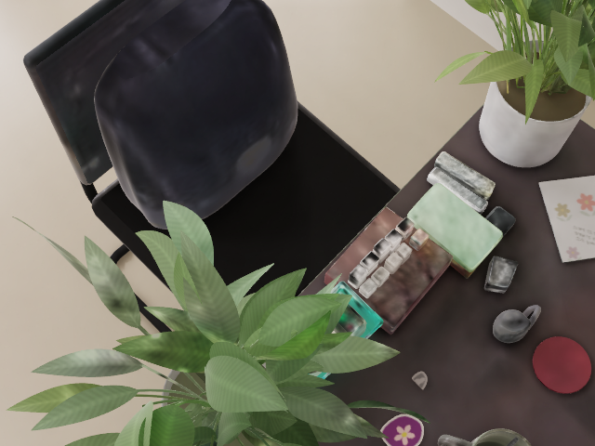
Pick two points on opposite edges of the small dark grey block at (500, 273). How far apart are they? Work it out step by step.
Real size: about 5.5 cm
Edges: (496, 292), (504, 258)
Size in the image = sqrt((504 - 496)^2 + (292 - 258)^2) = 35 px
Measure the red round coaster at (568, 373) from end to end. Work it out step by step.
Real size: about 9.1 cm
Edges: (540, 343), (583, 386)
Size in the image = sqrt((583 - 540)^2 + (386 - 343)^2) = 61 px
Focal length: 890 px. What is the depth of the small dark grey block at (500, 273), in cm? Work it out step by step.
Distance from the camera = focal length * real size / size in the image = 890 * 5.5 / 35 = 139.9 cm
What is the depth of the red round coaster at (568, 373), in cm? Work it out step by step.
Distance from the camera = focal length * real size / size in the image = 890 * 9.1 / 61 = 132.8 cm
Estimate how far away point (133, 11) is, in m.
1.477
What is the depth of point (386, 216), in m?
1.440
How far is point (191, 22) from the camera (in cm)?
149.2
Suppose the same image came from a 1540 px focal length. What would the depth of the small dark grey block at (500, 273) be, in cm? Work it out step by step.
Distance from the camera = focal length * real size / size in the image = 1540 * 5.5 / 35 = 242.0 cm
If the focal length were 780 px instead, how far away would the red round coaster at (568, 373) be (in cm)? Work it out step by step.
Distance from the camera = focal length * real size / size in the image = 780 * 9.1 / 61 = 116.4 cm
